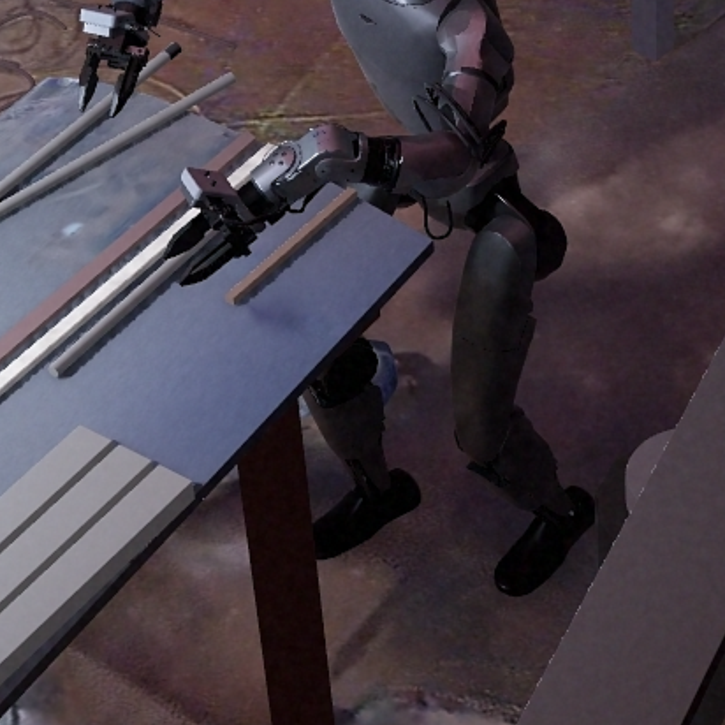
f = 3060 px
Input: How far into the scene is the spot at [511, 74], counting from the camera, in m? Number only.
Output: 3.83
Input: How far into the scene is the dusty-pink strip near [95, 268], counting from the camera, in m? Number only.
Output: 3.78
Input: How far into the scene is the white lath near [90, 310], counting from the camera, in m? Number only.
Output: 3.72
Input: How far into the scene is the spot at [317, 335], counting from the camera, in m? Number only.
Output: 3.68
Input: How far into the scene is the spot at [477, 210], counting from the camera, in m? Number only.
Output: 3.97
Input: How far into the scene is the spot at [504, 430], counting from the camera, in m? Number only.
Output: 4.10
